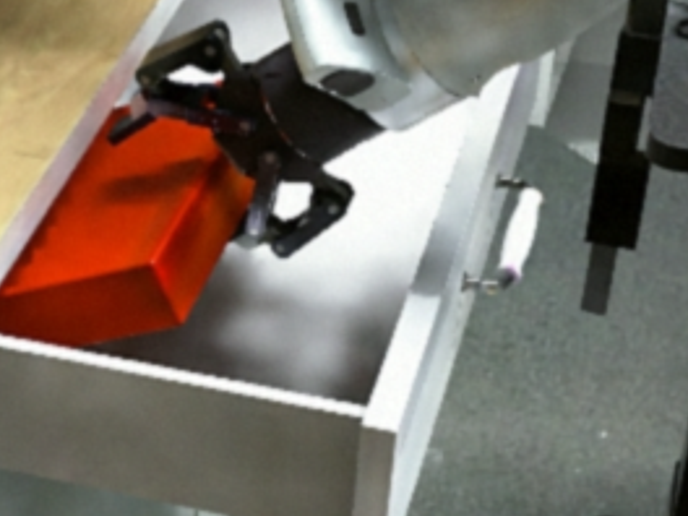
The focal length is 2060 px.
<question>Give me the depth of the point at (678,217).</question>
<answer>2.90 meters</answer>
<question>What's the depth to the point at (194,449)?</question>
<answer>1.19 meters</answer>
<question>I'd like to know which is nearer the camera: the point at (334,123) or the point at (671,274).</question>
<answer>the point at (334,123)</answer>
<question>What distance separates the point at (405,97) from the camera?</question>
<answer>1.18 meters</answer>
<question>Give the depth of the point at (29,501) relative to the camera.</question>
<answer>1.41 meters</answer>
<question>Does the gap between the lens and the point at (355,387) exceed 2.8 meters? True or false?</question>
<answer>false</answer>
